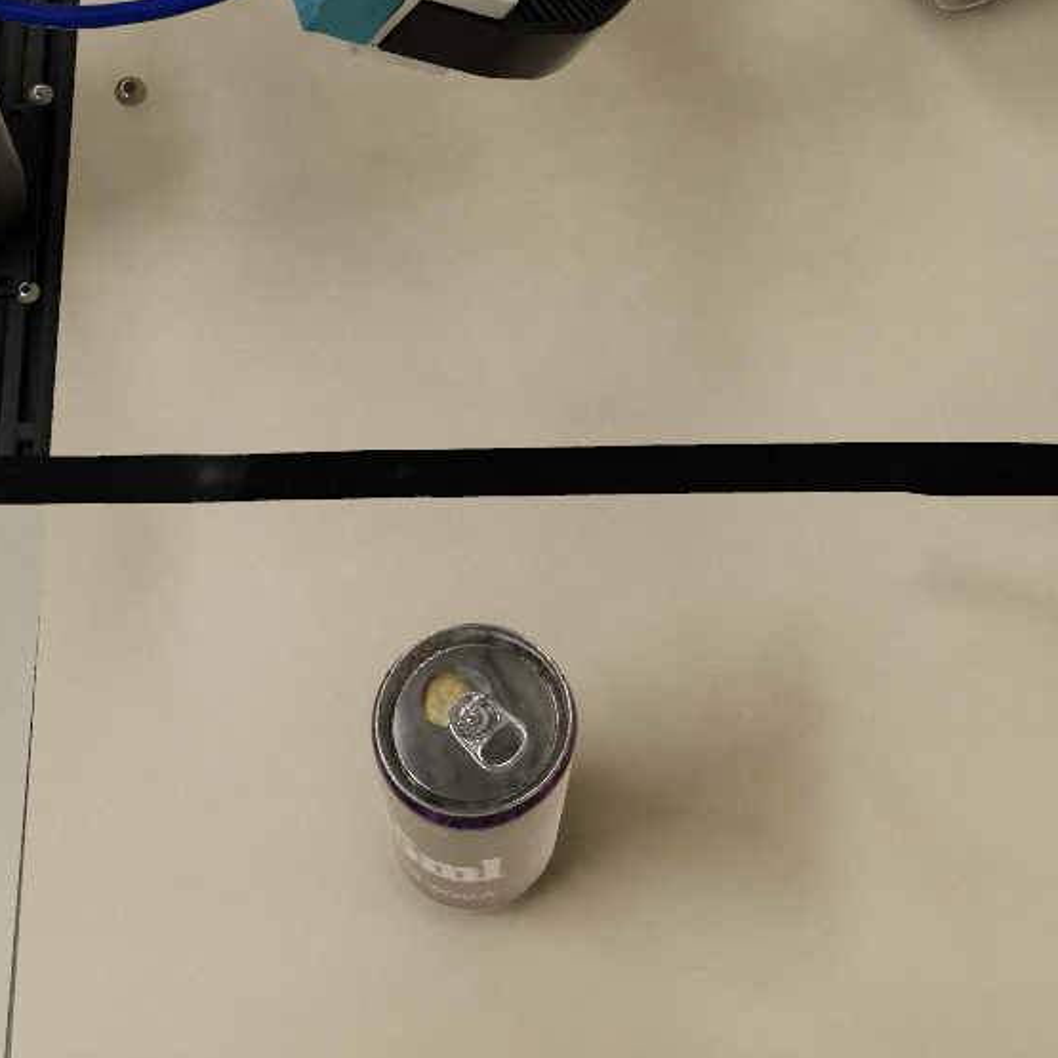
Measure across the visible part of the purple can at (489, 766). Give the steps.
True size: about 5.3 cm
Opposite edges: (375, 766), (571, 766)
Size in pixels = 571 - 375 = 196 px
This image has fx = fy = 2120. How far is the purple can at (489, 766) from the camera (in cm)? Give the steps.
Distance = focal length * true size / size in pixels = 2120 * 5.3 / 196 = 57.3 cm
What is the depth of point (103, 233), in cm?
79.0
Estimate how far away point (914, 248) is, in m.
0.785
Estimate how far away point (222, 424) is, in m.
0.766
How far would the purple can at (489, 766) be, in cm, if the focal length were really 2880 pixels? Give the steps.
Distance = focal length * true size / size in pixels = 2880 * 5.3 / 196 = 77.9 cm
